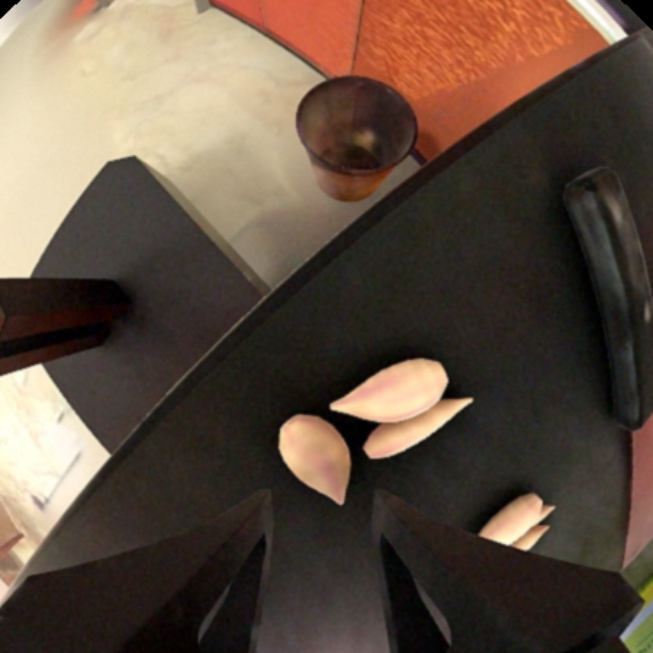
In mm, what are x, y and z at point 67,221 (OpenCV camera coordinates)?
(-665, -283, 585)

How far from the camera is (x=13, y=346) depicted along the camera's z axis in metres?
0.330

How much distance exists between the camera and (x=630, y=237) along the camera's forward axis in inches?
2.83

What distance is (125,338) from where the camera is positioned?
621mm

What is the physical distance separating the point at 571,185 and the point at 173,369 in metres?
0.709

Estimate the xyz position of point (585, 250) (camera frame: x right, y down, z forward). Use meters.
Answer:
(0.095, -0.029, 0.085)

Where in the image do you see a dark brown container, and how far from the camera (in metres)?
[364,132], 0.741 metres

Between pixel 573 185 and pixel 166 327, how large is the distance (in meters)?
0.696

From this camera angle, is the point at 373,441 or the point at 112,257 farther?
the point at 112,257

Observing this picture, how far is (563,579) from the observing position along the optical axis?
0.022 m

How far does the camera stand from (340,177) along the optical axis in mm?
619

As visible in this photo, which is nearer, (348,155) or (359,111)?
(359,111)

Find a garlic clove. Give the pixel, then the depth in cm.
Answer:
(302, 433), 8.4 cm

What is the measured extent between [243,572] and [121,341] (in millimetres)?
722

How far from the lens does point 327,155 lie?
0.822 meters

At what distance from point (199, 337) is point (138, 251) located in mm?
246

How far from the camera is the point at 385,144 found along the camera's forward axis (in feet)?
2.371

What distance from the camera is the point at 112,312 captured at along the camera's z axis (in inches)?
21.90

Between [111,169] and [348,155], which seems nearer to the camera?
[111,169]
